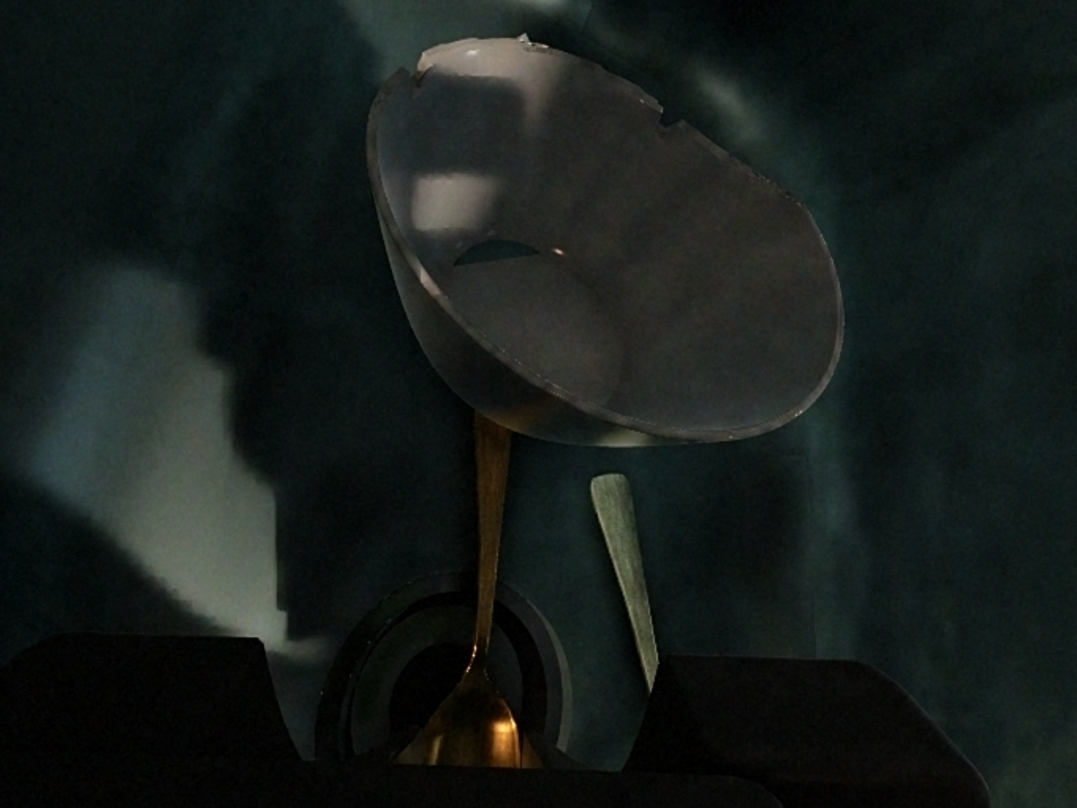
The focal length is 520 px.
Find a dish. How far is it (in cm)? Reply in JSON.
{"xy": [718, 309], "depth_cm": 20.9}
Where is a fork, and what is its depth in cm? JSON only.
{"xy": [622, 554], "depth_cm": 21.6}
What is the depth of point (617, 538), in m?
0.22
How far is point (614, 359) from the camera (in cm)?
23.1
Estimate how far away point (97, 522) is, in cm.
14.8
